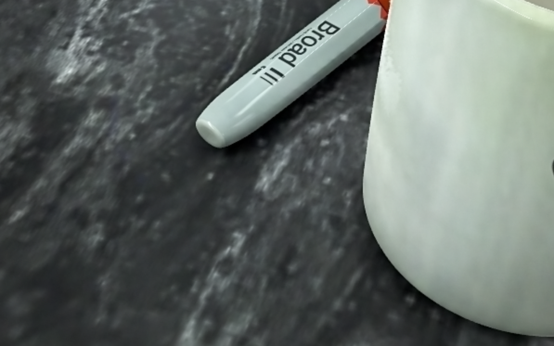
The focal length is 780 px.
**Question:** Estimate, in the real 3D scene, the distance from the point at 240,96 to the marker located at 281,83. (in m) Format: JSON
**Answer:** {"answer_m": 0.016}

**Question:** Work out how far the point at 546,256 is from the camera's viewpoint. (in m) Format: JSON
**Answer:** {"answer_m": 0.188}

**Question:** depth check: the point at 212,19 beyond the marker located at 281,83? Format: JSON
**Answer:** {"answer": true}

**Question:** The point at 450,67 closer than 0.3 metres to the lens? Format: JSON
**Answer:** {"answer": true}

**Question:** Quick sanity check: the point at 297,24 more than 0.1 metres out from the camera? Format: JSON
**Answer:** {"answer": true}

